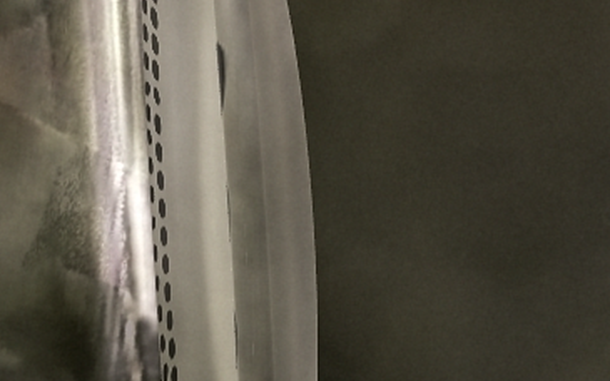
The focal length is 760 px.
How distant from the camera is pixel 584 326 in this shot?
0.23 m

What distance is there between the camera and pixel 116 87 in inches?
12.53

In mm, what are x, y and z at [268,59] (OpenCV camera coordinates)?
(-4, -15, 89)

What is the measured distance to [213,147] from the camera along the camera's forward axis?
234 mm

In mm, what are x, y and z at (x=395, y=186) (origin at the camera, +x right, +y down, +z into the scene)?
(31, -1, 267)

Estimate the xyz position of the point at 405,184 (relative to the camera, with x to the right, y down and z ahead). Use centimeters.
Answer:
(3.4, -0.2, 26.5)

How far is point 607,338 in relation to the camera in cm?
23.1

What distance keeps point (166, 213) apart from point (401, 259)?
0.10 m

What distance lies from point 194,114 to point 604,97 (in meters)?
0.14

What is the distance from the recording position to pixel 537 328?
0.24 metres

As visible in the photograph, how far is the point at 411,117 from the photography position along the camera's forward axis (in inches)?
10.19

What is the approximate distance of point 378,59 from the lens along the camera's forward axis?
263 mm

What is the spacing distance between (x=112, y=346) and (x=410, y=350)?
0.14 meters

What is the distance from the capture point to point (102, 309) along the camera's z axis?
336 millimetres

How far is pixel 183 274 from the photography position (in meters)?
0.30

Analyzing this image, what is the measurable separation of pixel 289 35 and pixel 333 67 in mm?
158
